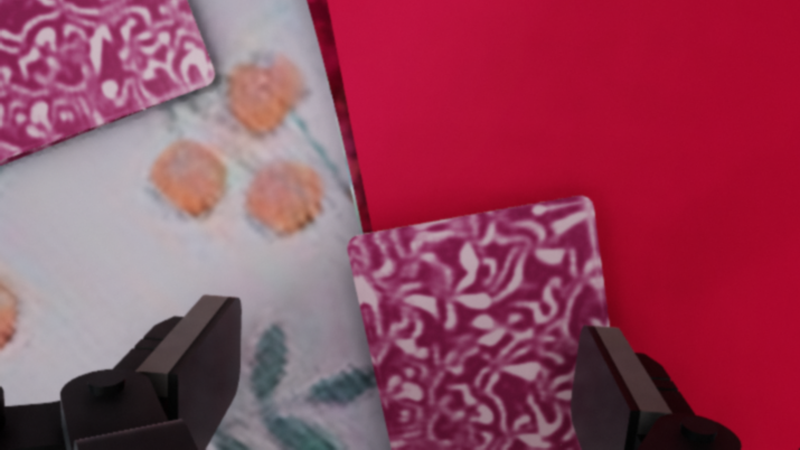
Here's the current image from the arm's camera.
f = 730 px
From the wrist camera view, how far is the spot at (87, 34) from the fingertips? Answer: Around 11.0 centimeters
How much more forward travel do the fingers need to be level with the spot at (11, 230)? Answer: Around 4.3 centimeters
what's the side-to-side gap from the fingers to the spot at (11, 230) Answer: Left 10.6 centimeters
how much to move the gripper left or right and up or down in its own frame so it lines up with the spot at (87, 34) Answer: Left 7.9 centimeters / up 6.4 centimeters
